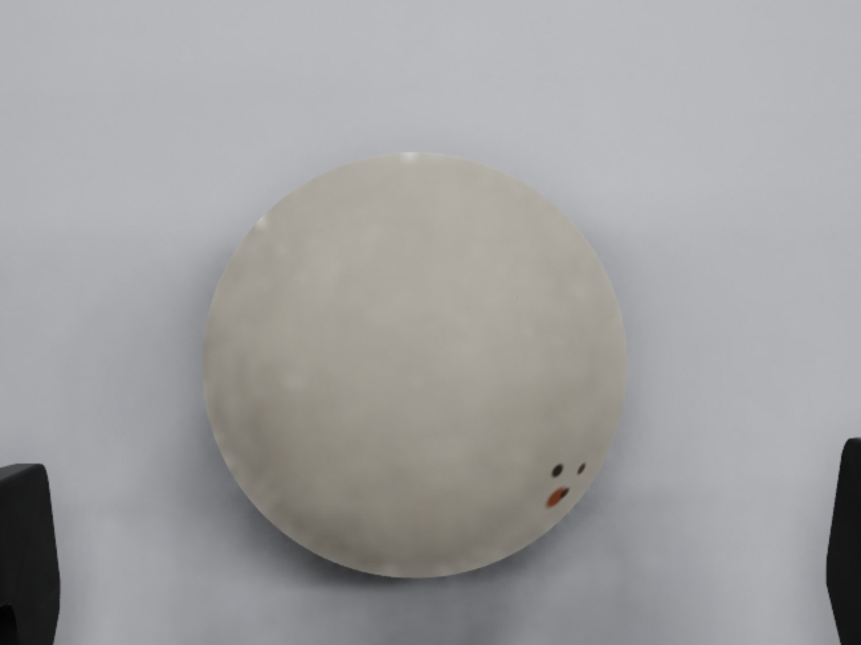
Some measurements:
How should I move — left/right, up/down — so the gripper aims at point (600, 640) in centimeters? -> right: 1.7, down: 2.1
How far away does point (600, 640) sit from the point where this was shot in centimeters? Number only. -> 15.3
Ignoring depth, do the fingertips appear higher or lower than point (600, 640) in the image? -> higher
